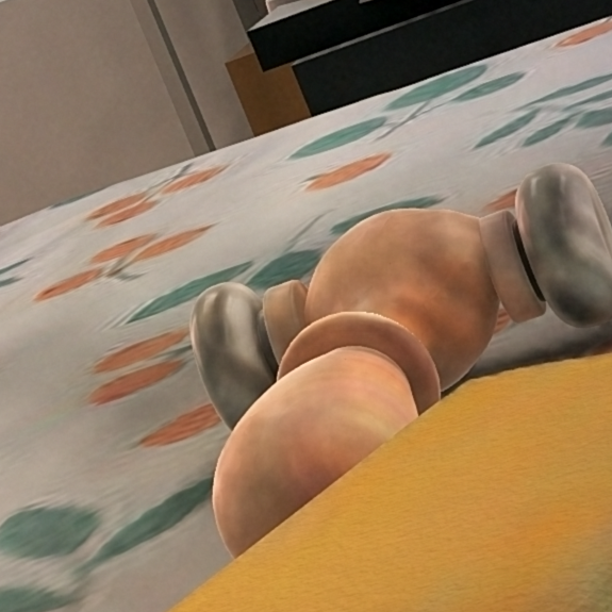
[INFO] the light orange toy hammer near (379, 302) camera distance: 47.0 centimeters
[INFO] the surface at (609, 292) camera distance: 47.3 centimeters
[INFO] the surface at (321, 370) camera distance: 41.4 centimeters
